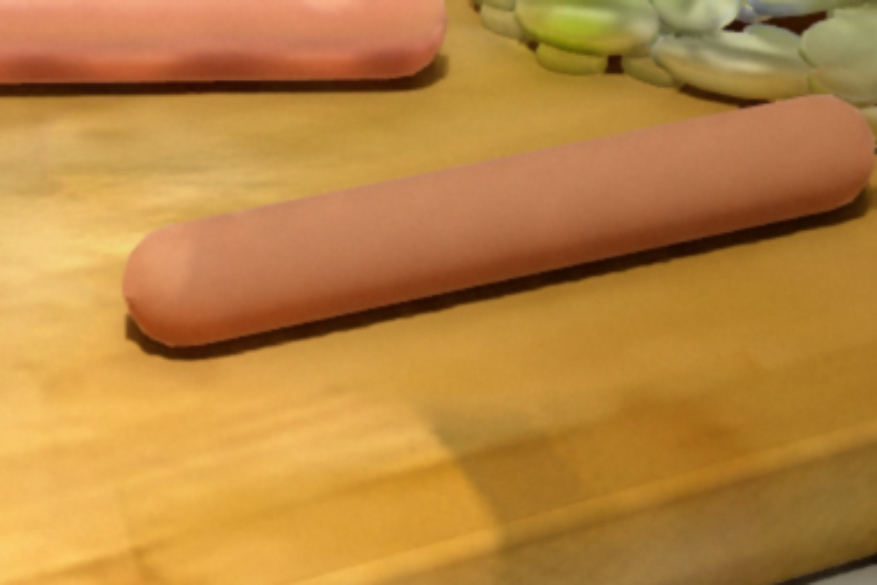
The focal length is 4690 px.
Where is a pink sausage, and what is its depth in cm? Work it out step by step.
Position in the image: (645, 196)
Opposite edges: (487, 161), (511, 278)
Size in pixels = sqrt((511 - 487)^2 + (278 - 161)^2) = 119 px
True size ≈ 1.8 cm
Distance = focal length * true size / size in pixels = 4690 * 1.8 / 119 = 70.9 cm
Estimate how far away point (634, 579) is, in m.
0.687
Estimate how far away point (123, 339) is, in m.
0.704
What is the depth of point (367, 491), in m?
0.675
